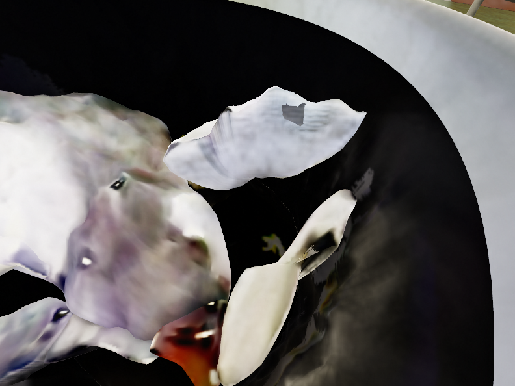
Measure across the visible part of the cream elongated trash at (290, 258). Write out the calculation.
Real span ~ 10.5 cm
Edge pixels: (217, 371), (333, 194)
Apparent span = sqrt((333 - 217)**2 + (371 - 194)**2) = 212 px
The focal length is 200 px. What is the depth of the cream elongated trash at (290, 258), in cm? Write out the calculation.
Distance from the camera = focal length * real span / apparent span = 200 * 10.5 / 212 = 9.9 cm
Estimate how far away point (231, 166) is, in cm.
12.2
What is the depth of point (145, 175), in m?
0.139
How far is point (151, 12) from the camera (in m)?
0.138
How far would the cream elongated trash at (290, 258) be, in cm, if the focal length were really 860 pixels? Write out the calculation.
Distance from the camera = focal length * real span / apparent span = 860 * 10.5 / 212 = 42.6 cm
